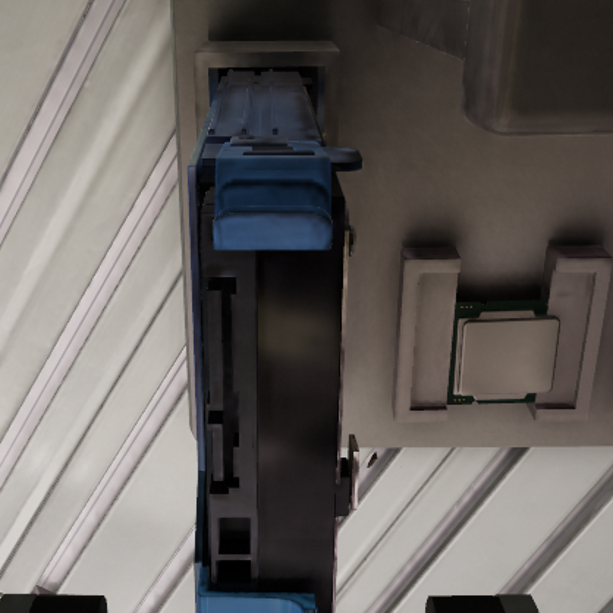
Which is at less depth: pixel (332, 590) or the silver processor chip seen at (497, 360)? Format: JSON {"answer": "pixel (332, 590)"}
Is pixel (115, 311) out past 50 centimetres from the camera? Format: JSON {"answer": false}
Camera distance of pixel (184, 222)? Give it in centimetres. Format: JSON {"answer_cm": 27.9}
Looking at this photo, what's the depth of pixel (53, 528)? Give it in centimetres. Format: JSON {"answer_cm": 32.7}
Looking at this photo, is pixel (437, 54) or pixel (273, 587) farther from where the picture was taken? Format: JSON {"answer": "pixel (437, 54)"}
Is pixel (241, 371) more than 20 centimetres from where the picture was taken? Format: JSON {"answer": false}
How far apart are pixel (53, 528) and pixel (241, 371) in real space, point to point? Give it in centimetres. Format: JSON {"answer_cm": 22.3}
